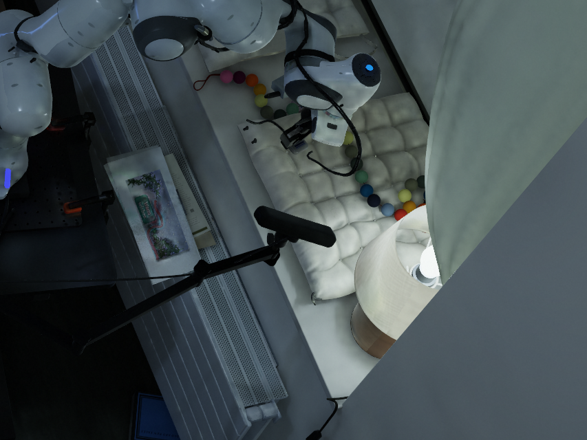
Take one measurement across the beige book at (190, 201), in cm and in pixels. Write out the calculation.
Physical size ≈ 22.5 cm
Edge pixels: (173, 154), (207, 246)
Size in pixels = √((207 − 173)² + (246 − 154)²) = 98 px
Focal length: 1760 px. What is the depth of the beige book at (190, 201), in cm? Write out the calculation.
Depth = focal length × physical size ÷ size in pixels = 1760 × 22.5 ÷ 98 = 404.1 cm
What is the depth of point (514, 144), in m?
2.971
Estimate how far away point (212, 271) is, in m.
3.262
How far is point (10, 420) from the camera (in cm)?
406.8
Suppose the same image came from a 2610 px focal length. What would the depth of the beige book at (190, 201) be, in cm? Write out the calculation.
Depth = focal length × physical size ÷ size in pixels = 2610 × 22.5 ÷ 98 = 599.2 cm
